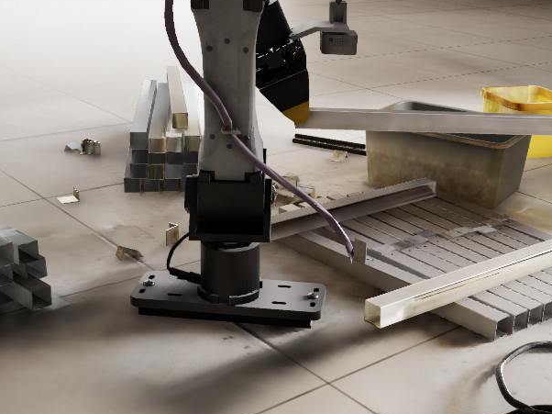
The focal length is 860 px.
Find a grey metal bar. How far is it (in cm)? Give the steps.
Location: (502, 291)
Endpoints: (500, 285), (539, 321)
Size in pixels = √((539 − 500)² + (321 − 285)²) = 53 px
True size ≈ 5.9 cm
Distance from the camera = focal length × true size / size in pixels = 860 × 5.9 / 53 = 95.7 cm
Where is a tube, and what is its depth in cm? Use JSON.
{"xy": [423, 124], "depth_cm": 106.3}
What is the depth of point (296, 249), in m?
1.08
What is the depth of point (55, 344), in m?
0.83
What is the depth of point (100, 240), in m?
1.08
